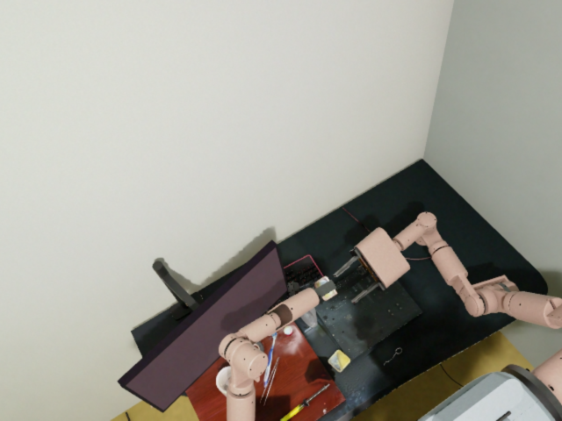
| the computer monitor at (191, 360) to pixel (529, 218) dist | 121 centimetres |
| distance camera to the computer monitor at (191, 360) | 145 centimetres |
| pixel (514, 179)/pixel (214, 305) farther from lens | Pixel (514, 179) |
| pixel (453, 399) camera depth | 94 centimetres |
